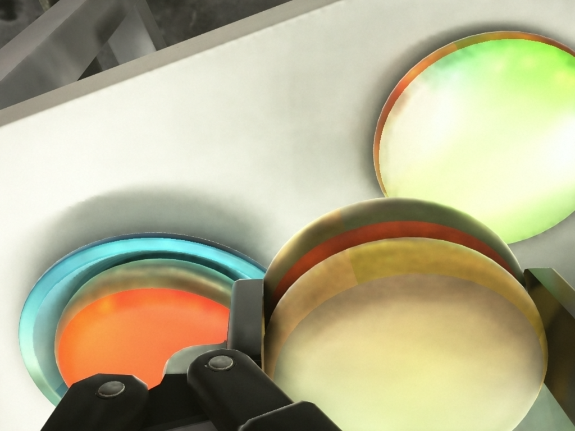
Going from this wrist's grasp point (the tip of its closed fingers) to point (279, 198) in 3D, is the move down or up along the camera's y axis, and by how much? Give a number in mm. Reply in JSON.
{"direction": "up", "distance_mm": 27}

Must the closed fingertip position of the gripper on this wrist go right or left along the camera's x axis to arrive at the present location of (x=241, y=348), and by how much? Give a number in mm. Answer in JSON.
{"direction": "left", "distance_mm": 34}

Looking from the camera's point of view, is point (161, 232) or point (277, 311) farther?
point (161, 232)

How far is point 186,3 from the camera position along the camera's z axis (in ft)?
3.131

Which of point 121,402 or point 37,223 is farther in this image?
point 37,223

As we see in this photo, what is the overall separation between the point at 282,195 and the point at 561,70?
0.090 metres

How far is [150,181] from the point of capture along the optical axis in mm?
215

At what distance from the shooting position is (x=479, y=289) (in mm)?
135

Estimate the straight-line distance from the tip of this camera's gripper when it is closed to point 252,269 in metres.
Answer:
0.053

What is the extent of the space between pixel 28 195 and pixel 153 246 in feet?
0.151

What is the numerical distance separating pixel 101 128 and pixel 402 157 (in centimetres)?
9.1

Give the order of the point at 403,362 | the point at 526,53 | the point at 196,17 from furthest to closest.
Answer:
1. the point at 196,17
2. the point at 526,53
3. the point at 403,362

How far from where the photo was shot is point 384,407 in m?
0.146

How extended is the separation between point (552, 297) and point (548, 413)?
0.242 ft

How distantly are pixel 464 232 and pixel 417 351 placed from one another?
0.030m

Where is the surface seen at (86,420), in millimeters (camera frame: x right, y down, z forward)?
(-32, 32, 106)

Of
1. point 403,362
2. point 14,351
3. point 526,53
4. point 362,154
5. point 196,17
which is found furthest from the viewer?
point 196,17

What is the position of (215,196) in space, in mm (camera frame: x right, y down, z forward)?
(-23, -6, 218)

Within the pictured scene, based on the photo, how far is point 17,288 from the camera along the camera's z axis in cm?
23.4

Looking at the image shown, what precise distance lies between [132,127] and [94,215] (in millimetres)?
35

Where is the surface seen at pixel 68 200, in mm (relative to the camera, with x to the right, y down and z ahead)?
(-70, -5, 217)

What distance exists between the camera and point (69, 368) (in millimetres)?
219

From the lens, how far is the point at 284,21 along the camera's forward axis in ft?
0.627

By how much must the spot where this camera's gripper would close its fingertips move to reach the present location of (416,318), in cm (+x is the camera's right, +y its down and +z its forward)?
(0.0, -0.1, -3.8)

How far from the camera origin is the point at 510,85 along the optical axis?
0.192 meters

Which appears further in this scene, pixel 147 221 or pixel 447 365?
pixel 147 221

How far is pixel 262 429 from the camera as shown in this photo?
96 mm
